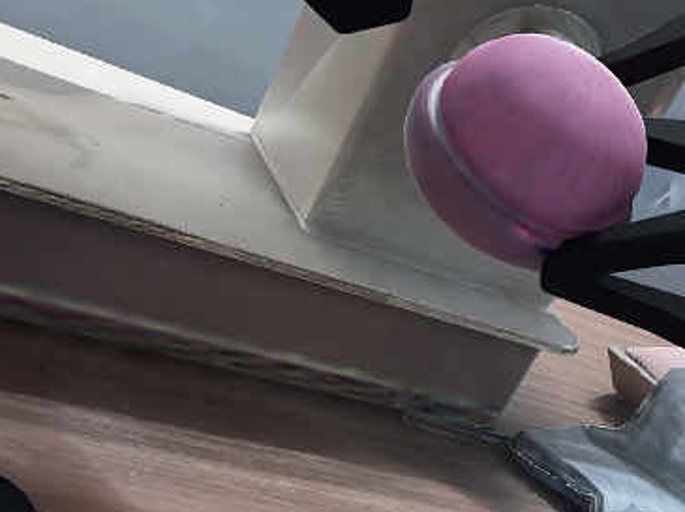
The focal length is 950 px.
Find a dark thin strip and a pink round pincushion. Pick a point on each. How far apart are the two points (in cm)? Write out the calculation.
Dark thin strip: at (500, 443), depth ≈ 43.3 cm
Pink round pincushion: at (522, 134), depth ≈ 22.6 cm
Offset across the image ≈ 9.5 cm
Depth offset = 43.3 − 22.6 = 20.7 cm
Straight-line distance = √(offset across the image² + depth offset²) = √(9.5² + 20.7²) = 22.8 cm
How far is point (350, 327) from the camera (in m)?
0.386
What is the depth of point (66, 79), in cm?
40.6
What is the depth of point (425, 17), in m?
0.352
